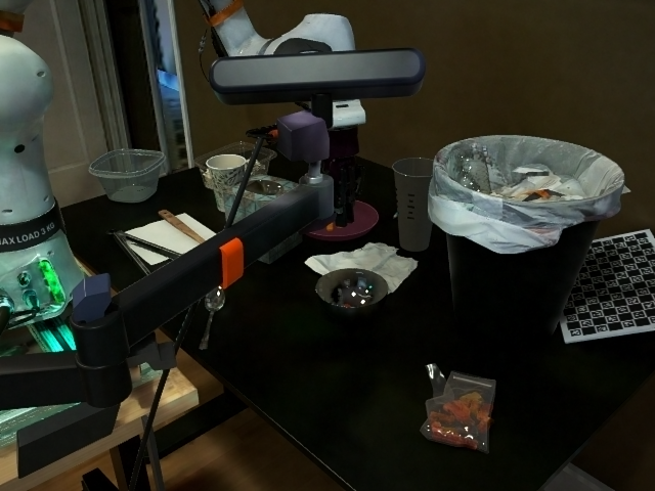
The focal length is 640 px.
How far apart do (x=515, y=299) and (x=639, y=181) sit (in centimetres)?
44.9

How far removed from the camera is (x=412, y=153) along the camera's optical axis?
5.328 feet

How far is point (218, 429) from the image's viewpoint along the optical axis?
1.869 m

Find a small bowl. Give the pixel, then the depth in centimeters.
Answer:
(367,281), 112.3 centimeters

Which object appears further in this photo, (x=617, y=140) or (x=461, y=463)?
(x=617, y=140)

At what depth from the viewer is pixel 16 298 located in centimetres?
90.9

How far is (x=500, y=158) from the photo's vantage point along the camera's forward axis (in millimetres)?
1069

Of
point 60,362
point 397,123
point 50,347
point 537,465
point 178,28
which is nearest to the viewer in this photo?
point 60,362

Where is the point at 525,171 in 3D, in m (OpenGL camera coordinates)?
(0.318, 0.119, -1.024)

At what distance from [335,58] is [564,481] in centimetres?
142.1

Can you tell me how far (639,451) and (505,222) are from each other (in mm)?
862

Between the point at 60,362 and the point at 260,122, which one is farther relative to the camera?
the point at 260,122

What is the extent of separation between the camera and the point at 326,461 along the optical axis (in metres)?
0.820

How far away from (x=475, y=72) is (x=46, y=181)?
0.925 m

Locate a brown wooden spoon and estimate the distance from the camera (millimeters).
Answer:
(190, 233), 1355 millimeters

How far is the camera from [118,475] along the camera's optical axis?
125.4cm

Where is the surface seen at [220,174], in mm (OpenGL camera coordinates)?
(-237, 157, -1411)

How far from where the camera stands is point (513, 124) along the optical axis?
1.374 m

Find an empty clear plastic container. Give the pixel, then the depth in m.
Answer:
[127,167], 1.601 m

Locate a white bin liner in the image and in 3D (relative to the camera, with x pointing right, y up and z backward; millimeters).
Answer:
(503, 234), at (239, 15, -868)

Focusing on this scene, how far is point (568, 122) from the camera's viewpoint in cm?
127.7
